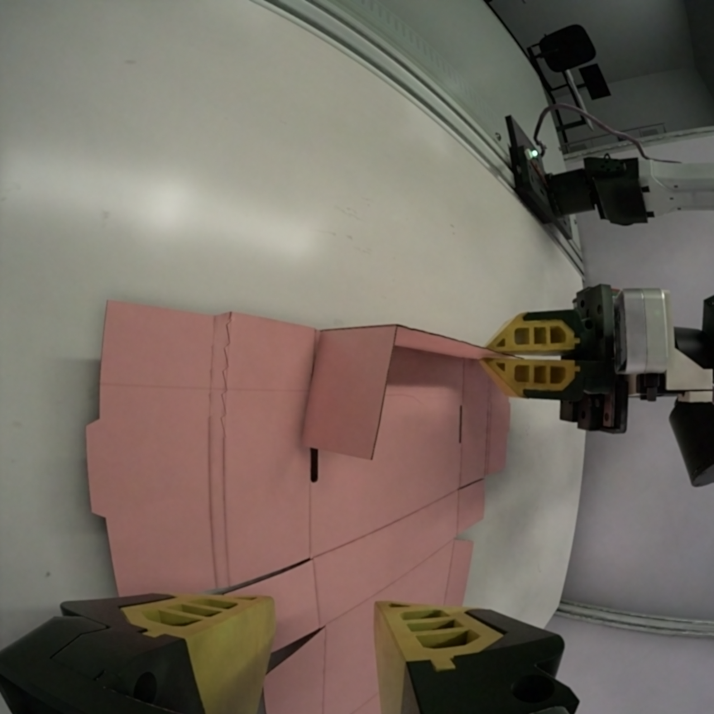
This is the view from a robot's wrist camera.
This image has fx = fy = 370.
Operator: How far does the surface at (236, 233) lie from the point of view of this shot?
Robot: ~144 mm
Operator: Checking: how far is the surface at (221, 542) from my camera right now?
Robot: ~108 mm
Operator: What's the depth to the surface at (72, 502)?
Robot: ~93 mm
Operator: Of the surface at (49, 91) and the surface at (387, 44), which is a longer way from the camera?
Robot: the surface at (387, 44)
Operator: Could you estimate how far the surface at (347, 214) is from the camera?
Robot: ~189 mm
